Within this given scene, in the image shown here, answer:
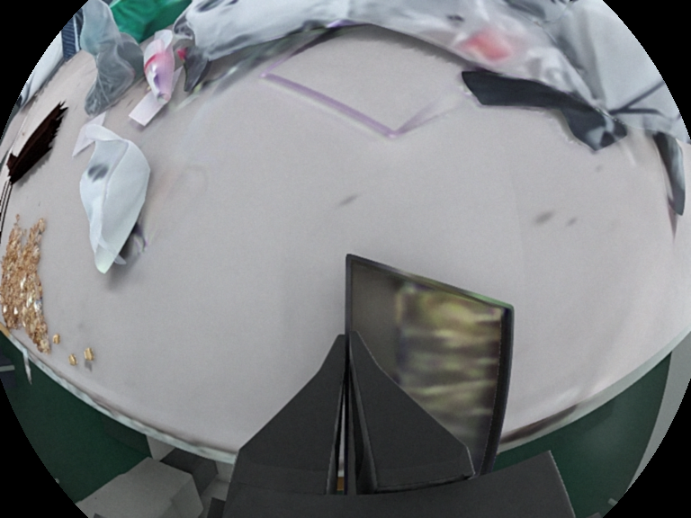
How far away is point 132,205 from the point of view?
0.152 metres

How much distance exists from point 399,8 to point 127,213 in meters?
0.316

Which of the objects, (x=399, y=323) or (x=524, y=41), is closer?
(x=399, y=323)

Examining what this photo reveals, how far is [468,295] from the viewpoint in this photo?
0.109 metres

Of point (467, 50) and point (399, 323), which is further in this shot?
point (467, 50)

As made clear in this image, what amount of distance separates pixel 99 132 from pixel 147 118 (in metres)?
0.089

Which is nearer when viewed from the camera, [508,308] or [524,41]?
[508,308]

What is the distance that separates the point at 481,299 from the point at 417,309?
0.108 feet

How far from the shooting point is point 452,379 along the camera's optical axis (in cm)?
11.0

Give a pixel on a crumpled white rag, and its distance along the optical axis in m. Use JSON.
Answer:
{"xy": [111, 179], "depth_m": 0.124}

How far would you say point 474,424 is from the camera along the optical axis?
105 mm

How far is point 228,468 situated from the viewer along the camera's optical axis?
55.4 cm

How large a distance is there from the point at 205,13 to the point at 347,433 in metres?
0.352

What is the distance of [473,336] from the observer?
4.45 inches

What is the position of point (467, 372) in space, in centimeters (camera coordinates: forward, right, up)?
(11.0, 6.3, -5.9)

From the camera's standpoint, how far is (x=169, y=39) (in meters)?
0.157

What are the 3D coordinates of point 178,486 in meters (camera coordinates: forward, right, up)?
(0.335, -0.409, -0.557)

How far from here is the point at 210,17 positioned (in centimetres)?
13.8
